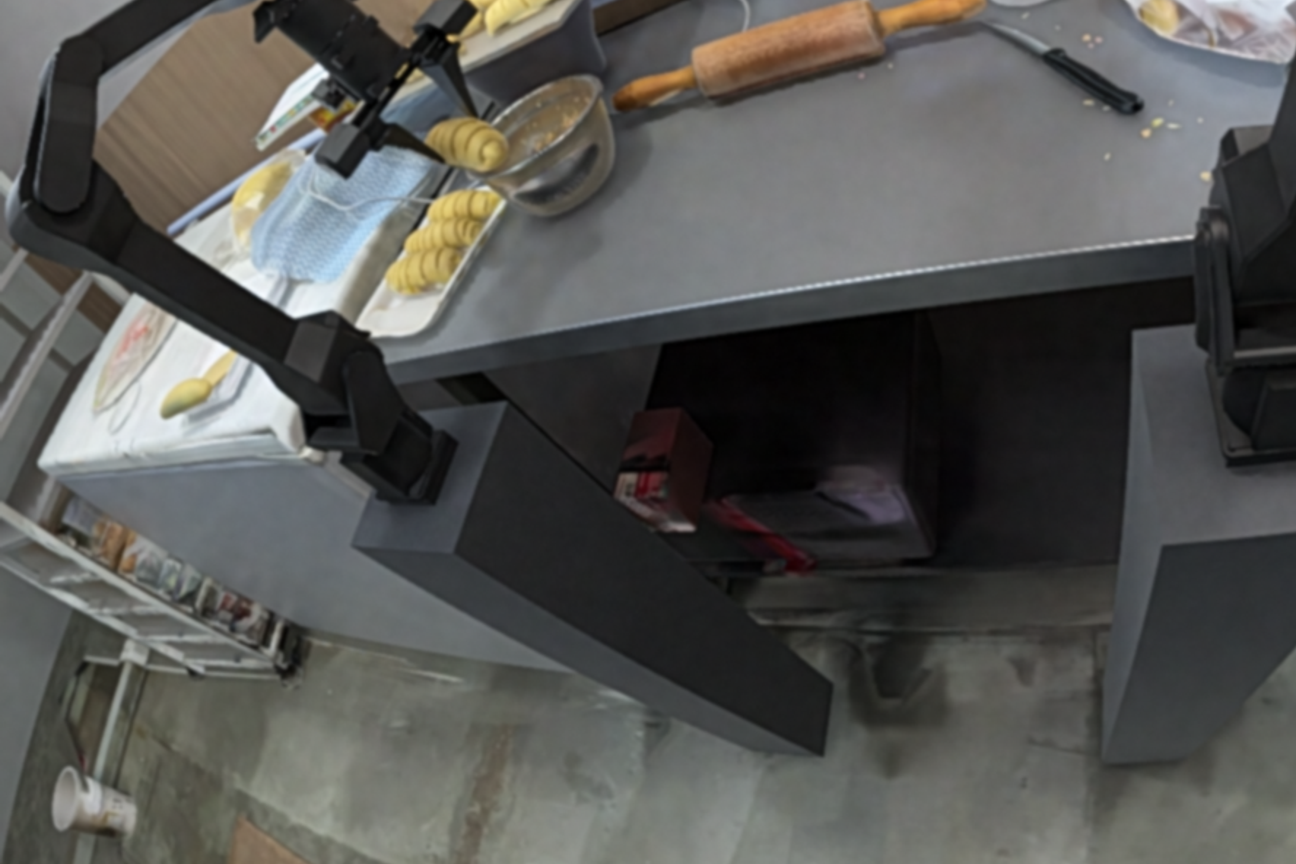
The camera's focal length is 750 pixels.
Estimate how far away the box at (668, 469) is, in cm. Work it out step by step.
Real span: about 12.4 cm
Opposite edges: (620, 459), (706, 477)
Span in pixels = sqrt((706 - 620)^2 + (477 - 459)^2) = 88 px
Depth = focal length * real span / span in pixels = 750 * 12.4 / 88 = 105.7 cm
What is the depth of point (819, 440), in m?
1.007
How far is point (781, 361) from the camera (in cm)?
111.6
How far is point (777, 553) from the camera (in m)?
1.147
